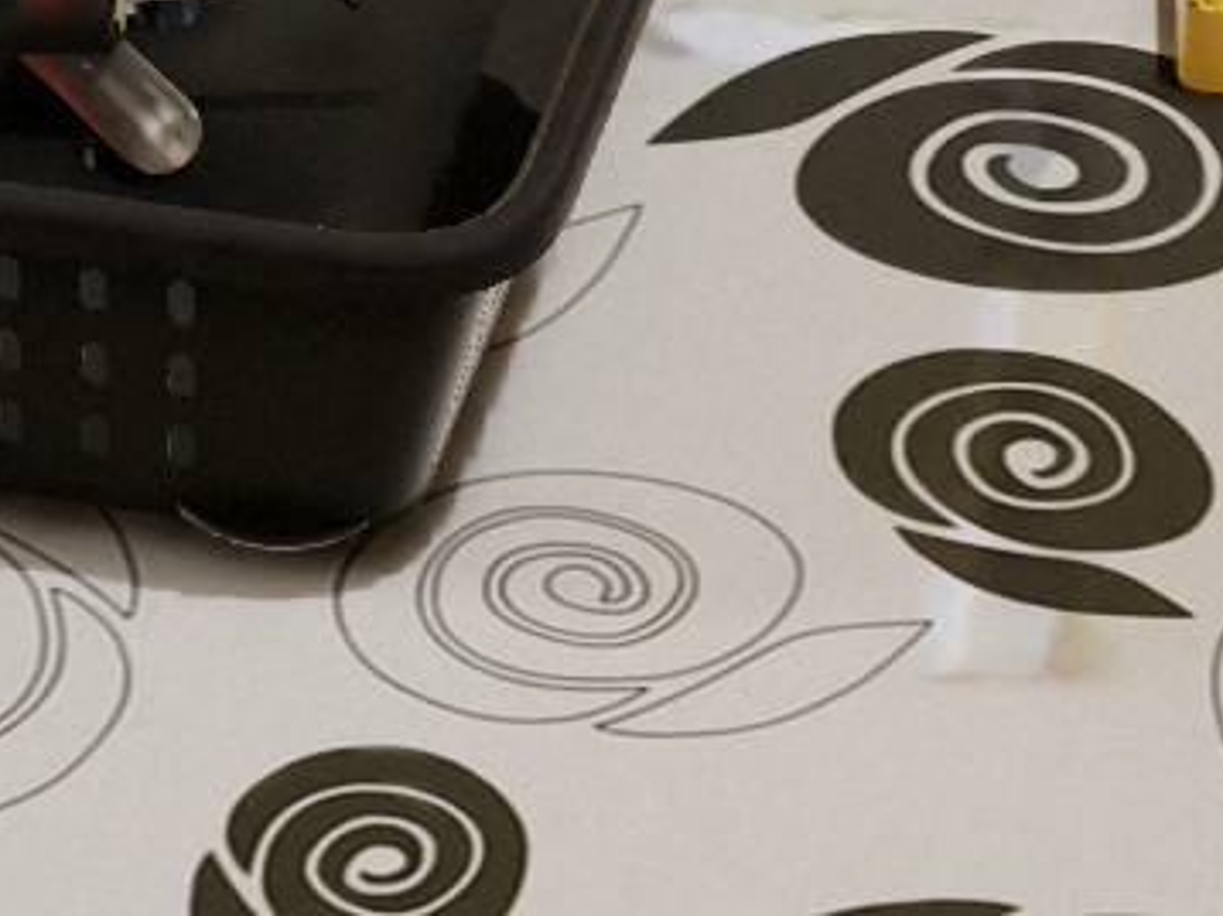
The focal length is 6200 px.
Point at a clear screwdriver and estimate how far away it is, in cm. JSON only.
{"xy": [145, 124], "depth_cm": 89.0}
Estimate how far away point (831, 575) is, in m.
0.83
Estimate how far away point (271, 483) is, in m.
0.82
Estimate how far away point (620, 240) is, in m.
0.89
